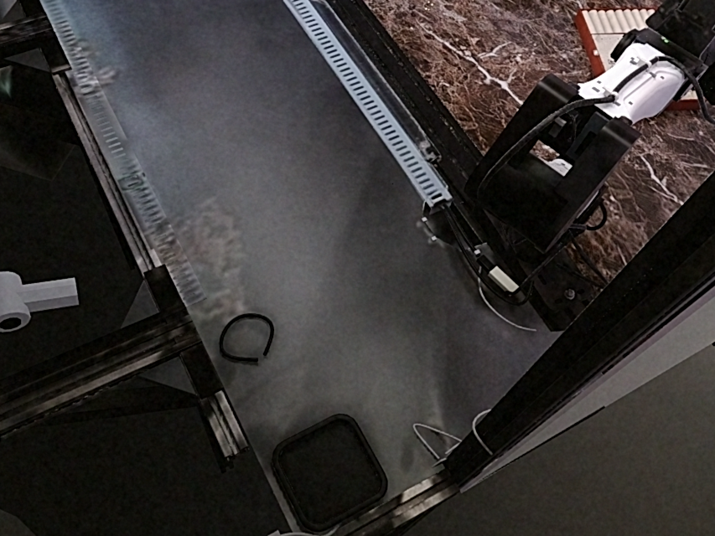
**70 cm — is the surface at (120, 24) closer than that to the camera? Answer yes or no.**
no

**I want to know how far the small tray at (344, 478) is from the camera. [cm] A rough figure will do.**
78

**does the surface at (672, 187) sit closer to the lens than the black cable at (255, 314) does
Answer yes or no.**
no

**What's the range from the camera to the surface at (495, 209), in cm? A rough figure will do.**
60

